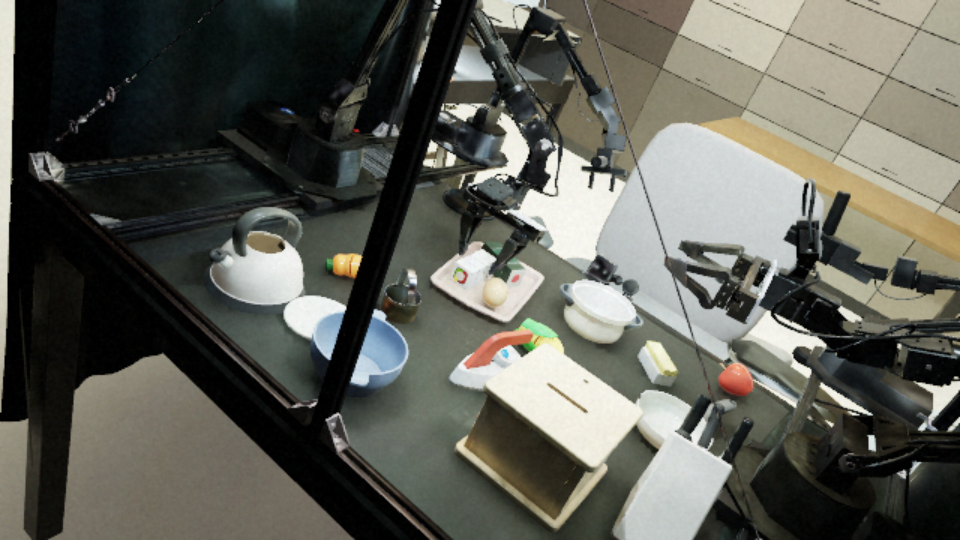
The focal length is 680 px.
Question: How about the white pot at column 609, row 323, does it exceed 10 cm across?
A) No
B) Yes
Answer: B

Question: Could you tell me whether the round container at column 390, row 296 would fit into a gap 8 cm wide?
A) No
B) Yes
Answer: B

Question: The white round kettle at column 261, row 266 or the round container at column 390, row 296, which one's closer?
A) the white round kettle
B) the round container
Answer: A

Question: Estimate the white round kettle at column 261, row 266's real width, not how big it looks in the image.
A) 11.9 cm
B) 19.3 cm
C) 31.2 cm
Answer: A

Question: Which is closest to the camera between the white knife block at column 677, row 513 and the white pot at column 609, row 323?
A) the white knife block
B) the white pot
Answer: A

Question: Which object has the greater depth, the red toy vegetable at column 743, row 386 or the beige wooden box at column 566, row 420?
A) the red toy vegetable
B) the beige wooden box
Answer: A

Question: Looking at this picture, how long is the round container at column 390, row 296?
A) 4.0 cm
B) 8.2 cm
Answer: B

